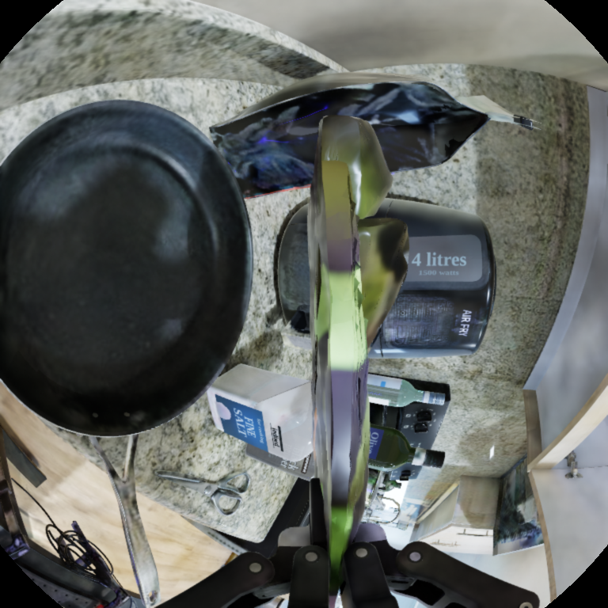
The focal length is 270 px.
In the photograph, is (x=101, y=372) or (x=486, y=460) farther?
(x=486, y=460)

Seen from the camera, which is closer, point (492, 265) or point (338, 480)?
point (338, 480)

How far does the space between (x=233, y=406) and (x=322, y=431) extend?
0.711ft

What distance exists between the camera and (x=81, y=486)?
0.712 metres

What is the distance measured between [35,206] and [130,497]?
23.9cm

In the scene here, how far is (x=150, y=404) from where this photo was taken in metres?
0.205

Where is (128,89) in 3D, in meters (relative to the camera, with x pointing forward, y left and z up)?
(0.154, 0.165, 0.203)

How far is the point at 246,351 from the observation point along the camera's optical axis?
37.3 cm

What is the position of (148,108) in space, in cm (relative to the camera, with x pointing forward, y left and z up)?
(14.8, 12.5, 15.6)

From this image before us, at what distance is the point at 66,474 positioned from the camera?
26.14 inches

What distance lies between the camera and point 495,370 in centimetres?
61.6

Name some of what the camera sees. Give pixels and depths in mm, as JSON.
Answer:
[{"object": "light green bottle", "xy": [400, 392], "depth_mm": 600}, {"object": "black frying pan", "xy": [83, 261], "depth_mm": 160}]

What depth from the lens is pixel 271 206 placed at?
15.42 inches

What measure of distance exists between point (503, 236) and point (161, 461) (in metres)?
0.685

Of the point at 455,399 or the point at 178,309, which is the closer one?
the point at 178,309

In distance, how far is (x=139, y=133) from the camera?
0.167 meters

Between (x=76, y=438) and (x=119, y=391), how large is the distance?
64 mm

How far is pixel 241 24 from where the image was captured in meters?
0.131
